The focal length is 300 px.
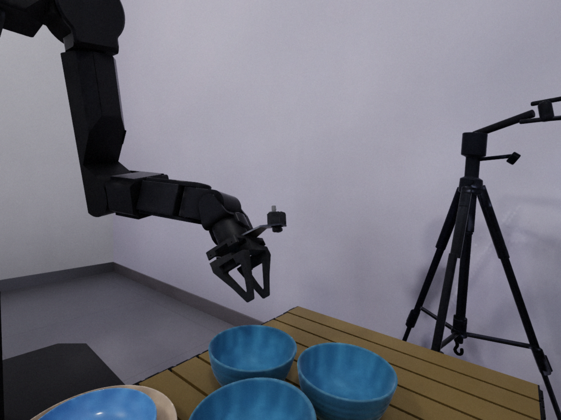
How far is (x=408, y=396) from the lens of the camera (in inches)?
18.67

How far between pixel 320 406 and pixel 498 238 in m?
0.63

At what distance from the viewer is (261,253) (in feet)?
1.80

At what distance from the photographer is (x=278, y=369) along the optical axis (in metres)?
0.43

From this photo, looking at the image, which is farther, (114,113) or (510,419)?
(114,113)

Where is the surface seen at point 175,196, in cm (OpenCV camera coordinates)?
(-20.1, -2.6, 58.0)

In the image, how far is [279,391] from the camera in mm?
385

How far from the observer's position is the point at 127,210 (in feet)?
2.05

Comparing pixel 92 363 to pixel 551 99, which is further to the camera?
pixel 92 363

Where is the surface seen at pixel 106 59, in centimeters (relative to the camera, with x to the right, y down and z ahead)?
(-35.4, -30.7, 61.5)

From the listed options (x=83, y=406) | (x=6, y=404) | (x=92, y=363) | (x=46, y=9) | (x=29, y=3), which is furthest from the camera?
(x=92, y=363)

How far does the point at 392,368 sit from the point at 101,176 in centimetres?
66.1

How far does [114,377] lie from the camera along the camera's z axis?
808 mm

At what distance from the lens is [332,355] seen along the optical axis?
1.612ft

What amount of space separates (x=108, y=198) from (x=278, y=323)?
1.540ft

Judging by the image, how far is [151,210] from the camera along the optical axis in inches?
23.60

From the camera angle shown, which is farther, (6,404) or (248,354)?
(6,404)

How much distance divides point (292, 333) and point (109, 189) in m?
0.50

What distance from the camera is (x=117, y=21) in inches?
23.83

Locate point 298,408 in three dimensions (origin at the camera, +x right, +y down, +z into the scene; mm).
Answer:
(21, 239, 363)

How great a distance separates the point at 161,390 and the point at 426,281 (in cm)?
76.8

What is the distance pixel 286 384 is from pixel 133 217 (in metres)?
0.46

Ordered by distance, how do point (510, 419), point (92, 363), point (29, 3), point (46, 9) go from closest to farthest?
point (510, 419)
point (29, 3)
point (46, 9)
point (92, 363)
